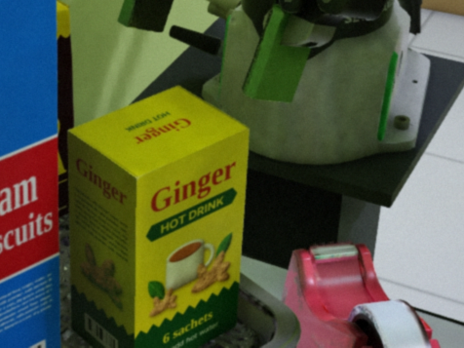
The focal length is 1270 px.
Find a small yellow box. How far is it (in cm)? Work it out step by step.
Pixel: (177, 233)
Edge pixels: (69, 216), (243, 216)
Size in pixels = 243 - 69 = 174 px
Real size ≈ 8.0 cm
Depth = focal length · real size / size in pixels = 1270 · 8.0 / 174 = 58.4 cm
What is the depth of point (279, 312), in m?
0.612
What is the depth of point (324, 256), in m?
0.820
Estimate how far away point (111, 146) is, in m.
0.548
